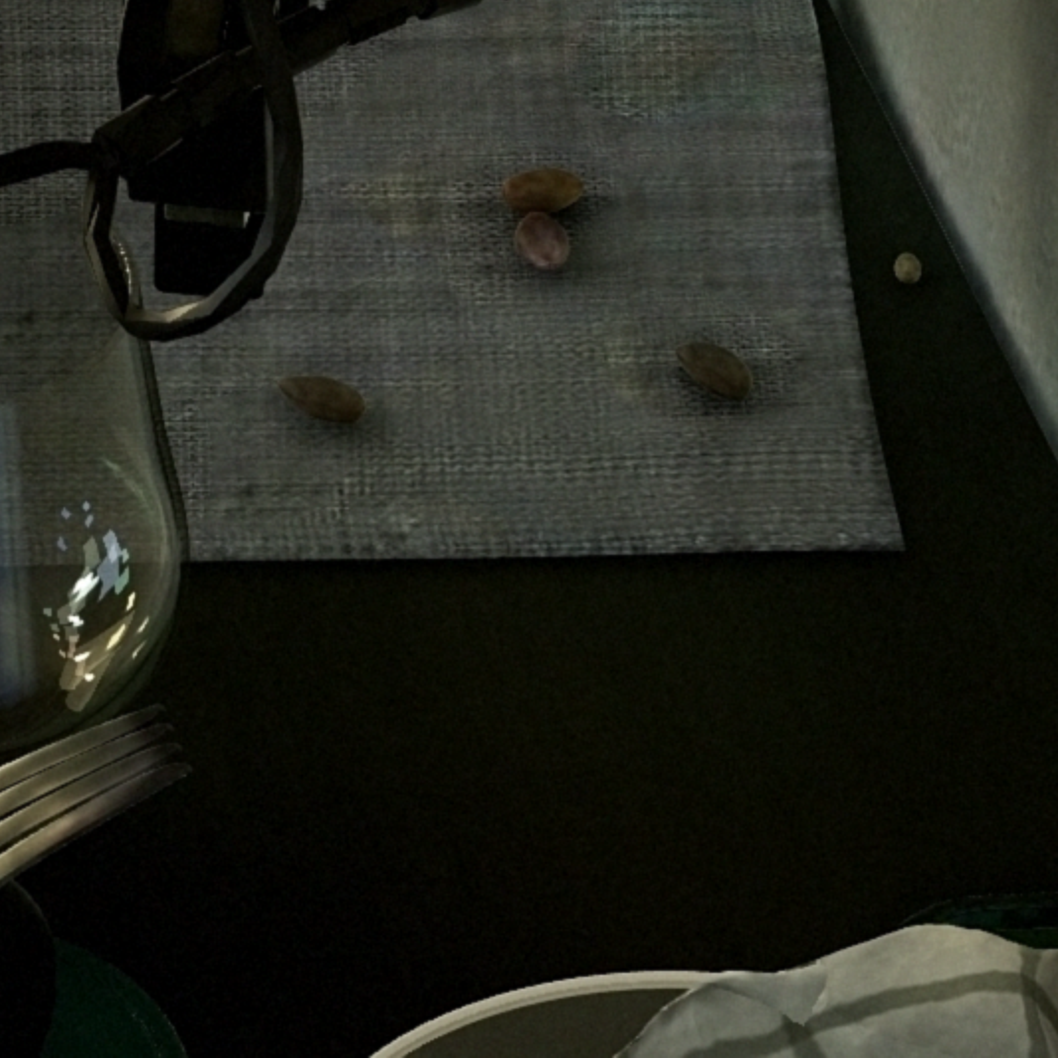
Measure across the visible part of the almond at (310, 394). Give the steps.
True size ≈ 1.9 cm
Edges: (277, 386), (366, 409)
Apparent size = √((366 − 277)² + (409 − 386)²) = 92 px
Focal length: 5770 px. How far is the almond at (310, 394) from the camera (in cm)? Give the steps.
Distance from the camera = focal length × true size / apparent size = 5770 × 1.9 / 92 = 119.2 cm
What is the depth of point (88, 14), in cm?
127.3
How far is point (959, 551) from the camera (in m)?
1.17
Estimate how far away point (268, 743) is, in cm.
111.9
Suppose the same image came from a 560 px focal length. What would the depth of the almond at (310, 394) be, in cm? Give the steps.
Distance from the camera = focal length × true size / apparent size = 560 × 1.9 / 92 = 11.6 cm
